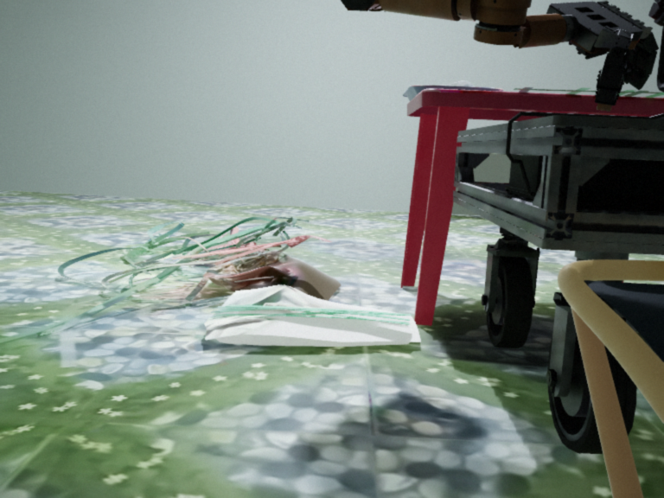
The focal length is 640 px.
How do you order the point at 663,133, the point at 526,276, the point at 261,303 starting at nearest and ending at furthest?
the point at 663,133 → the point at 526,276 → the point at 261,303

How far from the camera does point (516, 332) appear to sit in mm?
1096

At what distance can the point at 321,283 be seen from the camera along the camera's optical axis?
156.7cm

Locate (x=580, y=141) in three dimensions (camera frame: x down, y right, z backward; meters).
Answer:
(-0.108, 0.249, -0.638)

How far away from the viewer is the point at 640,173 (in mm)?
789

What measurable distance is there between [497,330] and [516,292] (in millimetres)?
137

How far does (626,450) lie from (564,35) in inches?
34.71

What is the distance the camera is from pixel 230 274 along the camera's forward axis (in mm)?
1546

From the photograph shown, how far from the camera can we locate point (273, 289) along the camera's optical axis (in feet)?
4.32

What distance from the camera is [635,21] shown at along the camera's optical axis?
1141 millimetres

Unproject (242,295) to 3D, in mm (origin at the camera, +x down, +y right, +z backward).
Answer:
(97, -188, -1335)

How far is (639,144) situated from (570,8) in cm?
60.8

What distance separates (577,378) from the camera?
2.441ft

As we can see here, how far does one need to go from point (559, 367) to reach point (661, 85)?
36.3 centimetres

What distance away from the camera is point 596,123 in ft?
2.05

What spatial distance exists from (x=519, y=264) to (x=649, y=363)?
0.80 meters

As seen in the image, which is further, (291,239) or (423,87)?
(291,239)

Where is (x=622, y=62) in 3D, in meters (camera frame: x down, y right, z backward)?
(-0.312, 0.487, -1.066)

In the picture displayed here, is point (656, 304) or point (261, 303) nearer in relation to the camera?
point (656, 304)

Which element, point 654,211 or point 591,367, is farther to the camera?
point 654,211

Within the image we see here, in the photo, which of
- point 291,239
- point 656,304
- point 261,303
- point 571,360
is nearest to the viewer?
point 656,304

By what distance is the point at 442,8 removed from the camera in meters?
1.03

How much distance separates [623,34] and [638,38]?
8.7cm
